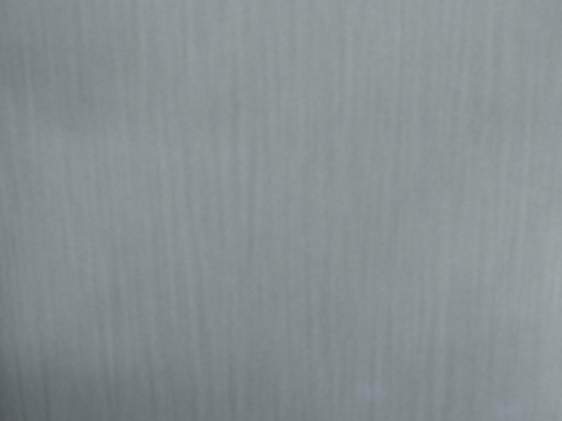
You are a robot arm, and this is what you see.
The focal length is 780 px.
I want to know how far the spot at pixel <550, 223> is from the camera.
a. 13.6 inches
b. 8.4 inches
b. 8.4 inches
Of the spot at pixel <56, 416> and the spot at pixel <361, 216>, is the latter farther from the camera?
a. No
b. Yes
a. No
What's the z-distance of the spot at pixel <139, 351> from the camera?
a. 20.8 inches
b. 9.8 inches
b. 9.8 inches
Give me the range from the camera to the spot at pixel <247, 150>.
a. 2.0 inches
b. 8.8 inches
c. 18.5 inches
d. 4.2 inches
b. 8.8 inches
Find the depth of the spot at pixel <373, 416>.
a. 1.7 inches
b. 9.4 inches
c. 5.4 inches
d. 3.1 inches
b. 9.4 inches
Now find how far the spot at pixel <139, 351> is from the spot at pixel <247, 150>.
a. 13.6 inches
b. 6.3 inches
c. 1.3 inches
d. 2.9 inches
d. 2.9 inches
